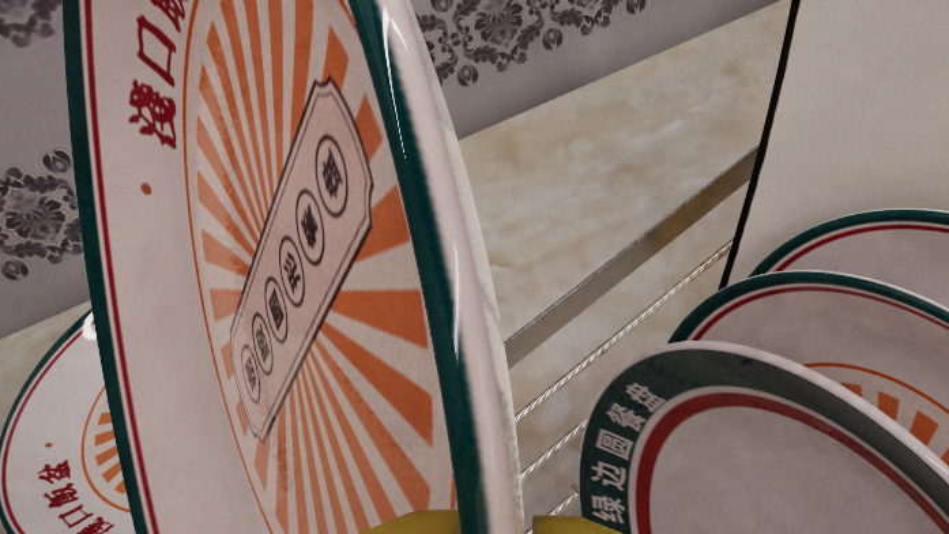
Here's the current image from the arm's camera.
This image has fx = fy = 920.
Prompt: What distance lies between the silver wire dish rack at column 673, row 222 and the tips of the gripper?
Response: 28.3 cm, roughly.

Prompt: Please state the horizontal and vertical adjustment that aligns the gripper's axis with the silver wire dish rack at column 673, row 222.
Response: Move 6.5 cm to the right and 9.4 cm down.

